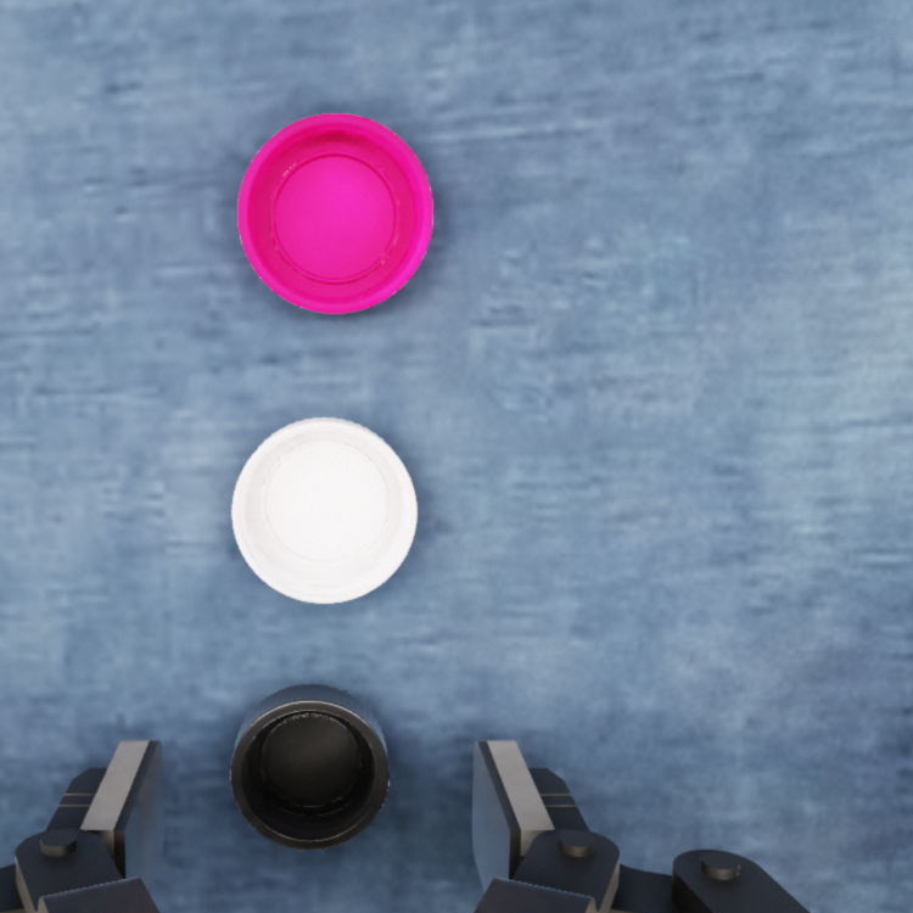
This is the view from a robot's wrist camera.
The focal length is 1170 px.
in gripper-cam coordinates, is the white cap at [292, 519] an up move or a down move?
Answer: up
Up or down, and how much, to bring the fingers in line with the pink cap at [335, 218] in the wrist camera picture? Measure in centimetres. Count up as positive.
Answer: 10
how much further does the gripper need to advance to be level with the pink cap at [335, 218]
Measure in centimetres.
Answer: 2
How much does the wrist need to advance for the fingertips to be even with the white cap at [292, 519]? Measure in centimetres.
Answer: 2
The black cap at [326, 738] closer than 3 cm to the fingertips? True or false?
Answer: True.
